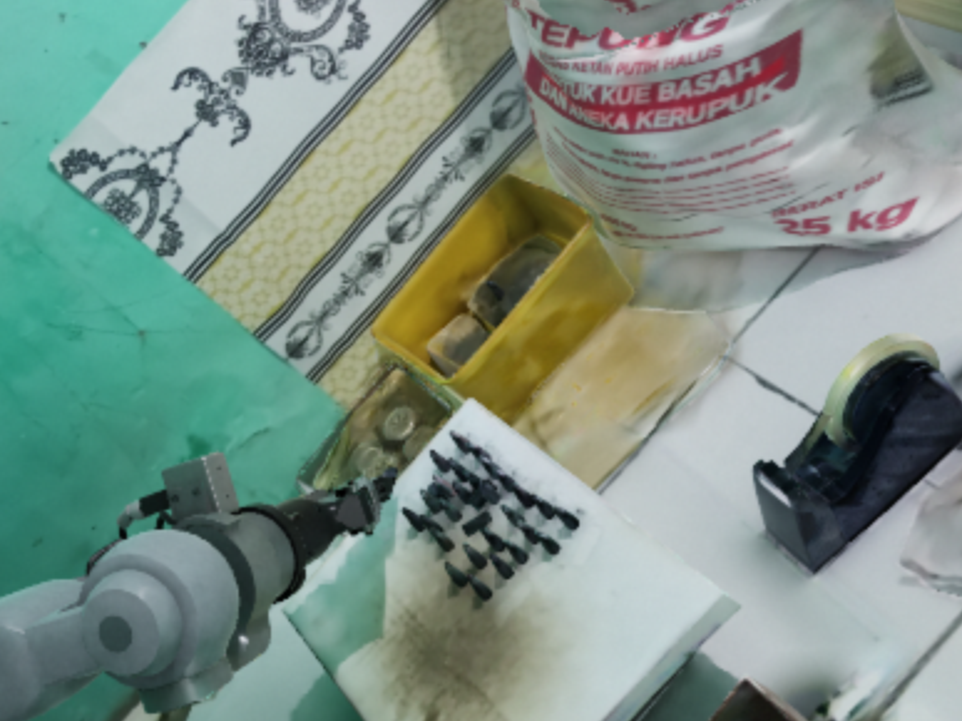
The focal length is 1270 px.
the black tape dispenser at [838, 491] long side (m):
0.18
range to the yellow plastic box at [575, 279] (m):
1.17
the black tape dispenser at [838, 491] depth value (m):
0.93
